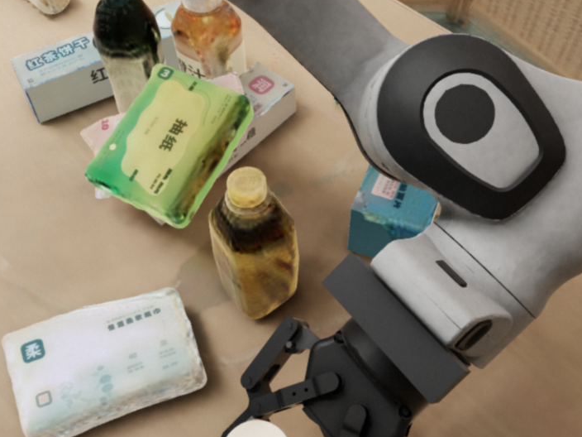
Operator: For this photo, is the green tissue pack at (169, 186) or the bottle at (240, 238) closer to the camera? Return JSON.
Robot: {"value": "bottle"}
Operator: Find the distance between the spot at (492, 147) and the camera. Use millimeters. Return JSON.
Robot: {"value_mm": 358}
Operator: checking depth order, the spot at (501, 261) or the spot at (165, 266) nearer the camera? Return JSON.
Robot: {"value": "spot at (501, 261)"}
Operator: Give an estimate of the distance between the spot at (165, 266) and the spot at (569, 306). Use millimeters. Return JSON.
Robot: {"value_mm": 387}
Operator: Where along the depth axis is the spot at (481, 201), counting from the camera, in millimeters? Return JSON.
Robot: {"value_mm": 368}
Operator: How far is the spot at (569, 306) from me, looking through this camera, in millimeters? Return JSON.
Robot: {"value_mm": 612}
